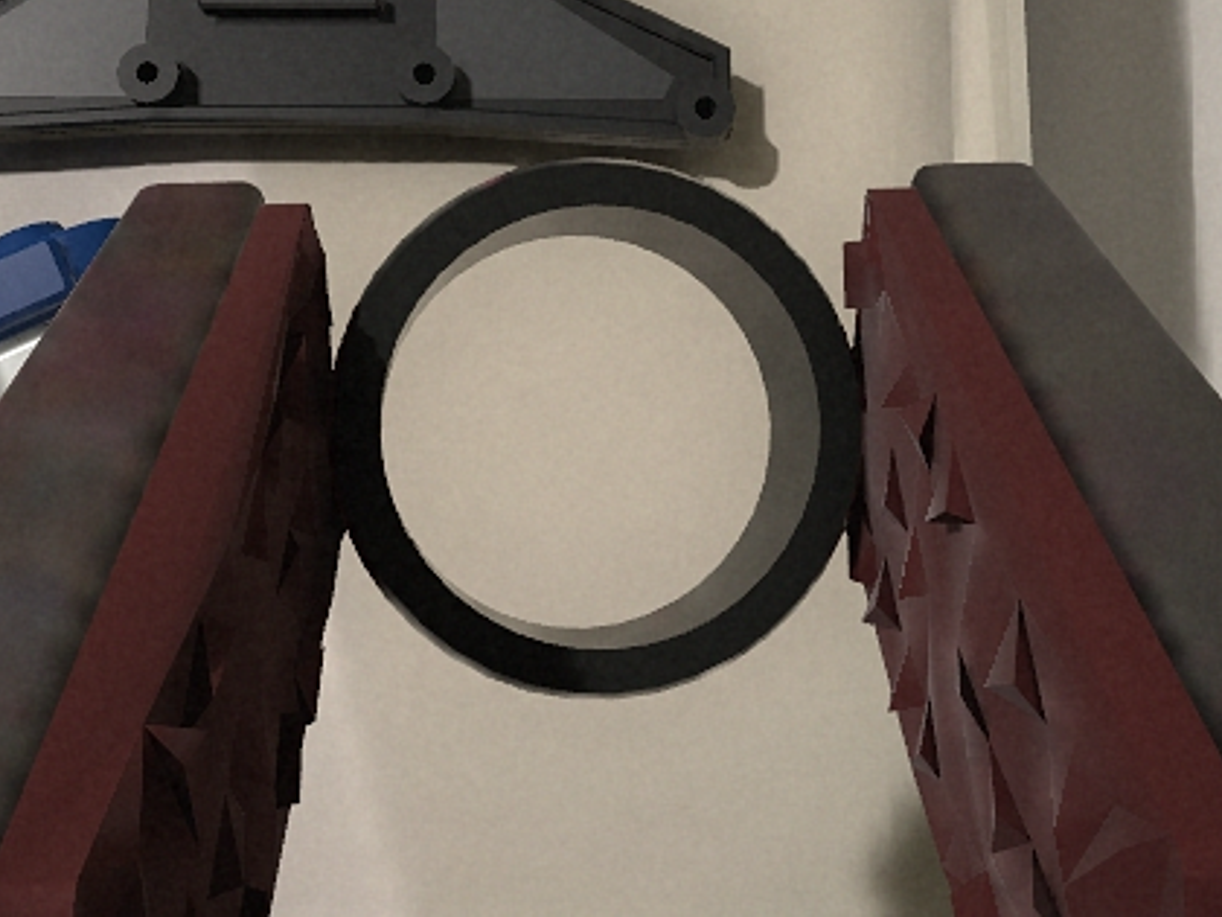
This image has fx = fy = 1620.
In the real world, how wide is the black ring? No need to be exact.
About 2 cm across.
